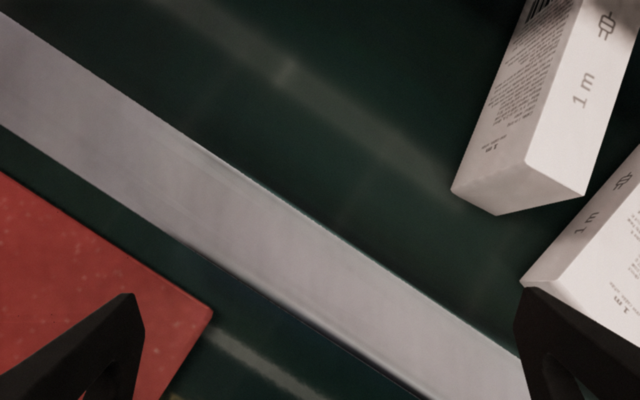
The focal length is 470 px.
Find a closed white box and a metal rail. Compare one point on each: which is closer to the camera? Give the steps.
Closed white box: pixel (543, 124), depth ≈ 18.4 cm
Metal rail: pixel (318, 294), depth ≈ 20.9 cm
Depths: 18.4 < 20.9
Closer: closed white box
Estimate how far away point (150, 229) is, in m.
0.206
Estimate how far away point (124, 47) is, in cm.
22.0
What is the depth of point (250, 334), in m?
0.207
